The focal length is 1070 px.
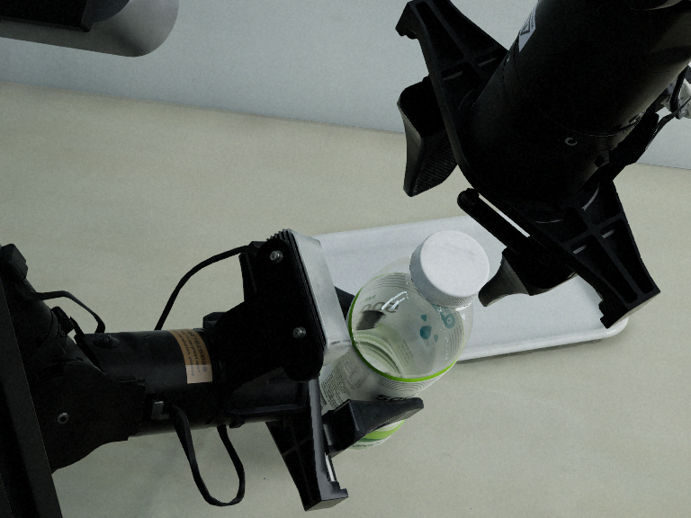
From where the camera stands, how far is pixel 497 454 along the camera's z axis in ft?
2.51

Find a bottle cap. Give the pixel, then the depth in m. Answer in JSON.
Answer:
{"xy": [440, 269], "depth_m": 0.547}

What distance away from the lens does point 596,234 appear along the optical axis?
0.44 m

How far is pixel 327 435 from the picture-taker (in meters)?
0.62

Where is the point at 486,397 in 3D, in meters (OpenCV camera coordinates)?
(0.107, 0.106, 0.813)

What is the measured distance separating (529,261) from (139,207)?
672 millimetres

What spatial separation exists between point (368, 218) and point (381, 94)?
186 mm

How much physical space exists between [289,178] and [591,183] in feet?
2.19

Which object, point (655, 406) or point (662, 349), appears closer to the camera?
point (655, 406)

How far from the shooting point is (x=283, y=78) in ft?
3.87

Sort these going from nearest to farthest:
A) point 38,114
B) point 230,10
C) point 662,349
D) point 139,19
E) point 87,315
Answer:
point 139,19
point 662,349
point 87,315
point 230,10
point 38,114

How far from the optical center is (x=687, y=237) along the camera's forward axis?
984 mm

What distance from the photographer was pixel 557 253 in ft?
1.43

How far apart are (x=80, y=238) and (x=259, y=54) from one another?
30.0cm

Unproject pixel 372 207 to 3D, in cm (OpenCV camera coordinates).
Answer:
(2.6, -5.0, 104.4)

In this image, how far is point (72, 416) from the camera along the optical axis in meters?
0.53

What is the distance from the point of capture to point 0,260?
49.8cm

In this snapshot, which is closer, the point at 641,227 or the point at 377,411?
the point at 377,411
